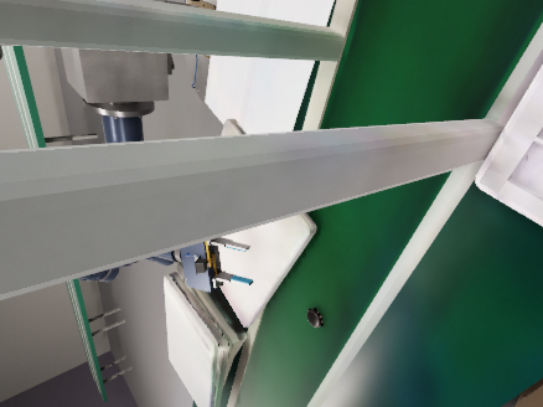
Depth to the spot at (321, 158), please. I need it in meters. approx. 0.197 metres
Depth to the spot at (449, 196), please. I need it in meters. approx. 0.453 metres
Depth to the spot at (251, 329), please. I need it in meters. approx. 1.087 metres
